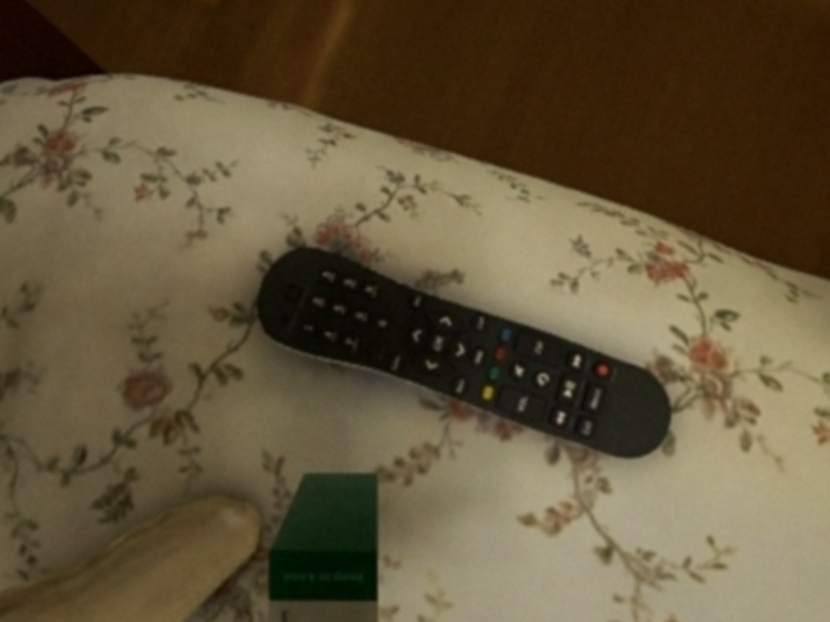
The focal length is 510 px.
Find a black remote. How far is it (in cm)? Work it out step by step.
Location: (329, 312)
Opposite edges: (261, 284), (671, 420)
Size in pixels = sqrt((671 - 261)**2 + (420 - 284)**2) = 432 px
Physical size ~ 19.3 cm
Depth = focal length * physical size / size in pixels = 510 * 19.3 / 432 = 22.8 cm
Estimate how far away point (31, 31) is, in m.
0.348
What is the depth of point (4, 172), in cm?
28.8
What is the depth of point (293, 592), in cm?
10.4
